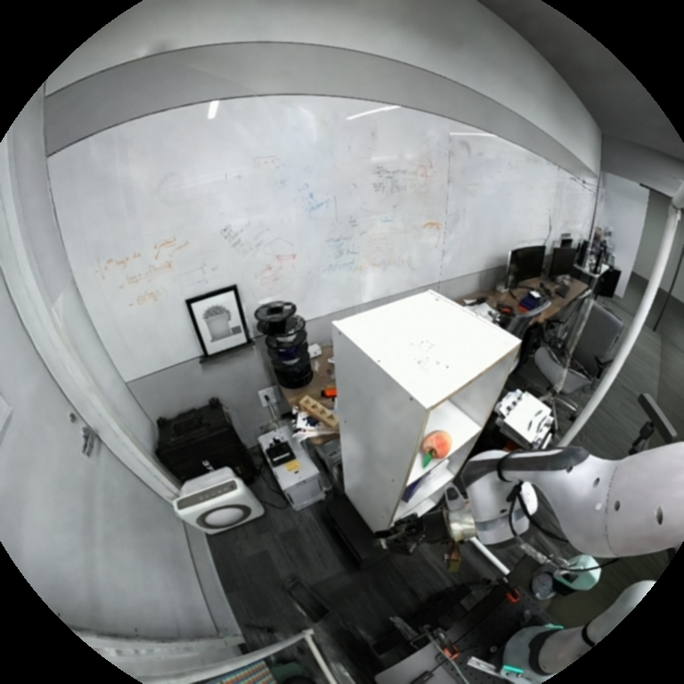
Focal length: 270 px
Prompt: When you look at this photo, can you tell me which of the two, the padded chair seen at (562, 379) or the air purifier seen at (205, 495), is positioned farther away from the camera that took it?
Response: The padded chair.

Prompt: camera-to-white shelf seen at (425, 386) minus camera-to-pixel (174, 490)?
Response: -0.83 metres.

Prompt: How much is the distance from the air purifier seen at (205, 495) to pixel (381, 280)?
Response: 1.59 metres.

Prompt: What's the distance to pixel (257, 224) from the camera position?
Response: 1.13 metres.

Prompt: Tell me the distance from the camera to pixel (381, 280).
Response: 1.66 metres.

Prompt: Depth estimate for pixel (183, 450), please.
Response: 1.24 metres.

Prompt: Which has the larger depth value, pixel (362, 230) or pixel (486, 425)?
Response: Pixel (486, 425).

